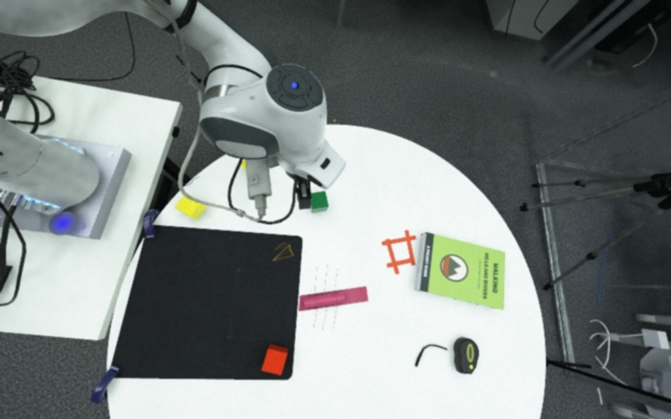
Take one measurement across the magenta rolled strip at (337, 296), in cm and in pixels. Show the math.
Actual size ≈ 19.5 cm
Edges: (298, 304), (366, 292)
Size in pixels = √((366 - 298)² + (304 - 292)²) = 69 px
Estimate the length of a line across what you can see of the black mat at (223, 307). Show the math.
Actual size ≈ 43.0 cm
Edges: (127, 300), (296, 313)
Size in pixels = √((296 - 127)² + (313 - 300)²) = 169 px
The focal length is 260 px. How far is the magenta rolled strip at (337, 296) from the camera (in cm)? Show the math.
Depth = focal length × actual size / size in pixels = 260 × 19.5 / 69 = 73.5 cm
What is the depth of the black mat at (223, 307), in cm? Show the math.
Depth = focal length × actual size / size in pixels = 260 × 43.0 / 169 = 66.2 cm
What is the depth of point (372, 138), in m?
0.88
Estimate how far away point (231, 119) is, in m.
0.33
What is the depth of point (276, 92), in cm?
31.1
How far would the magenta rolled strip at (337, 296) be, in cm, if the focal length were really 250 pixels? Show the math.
Depth = focal length × actual size / size in pixels = 250 × 19.5 / 69 = 70.7 cm
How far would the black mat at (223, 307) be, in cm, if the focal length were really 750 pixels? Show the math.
Depth = focal length × actual size / size in pixels = 750 × 43.0 / 169 = 190.8 cm
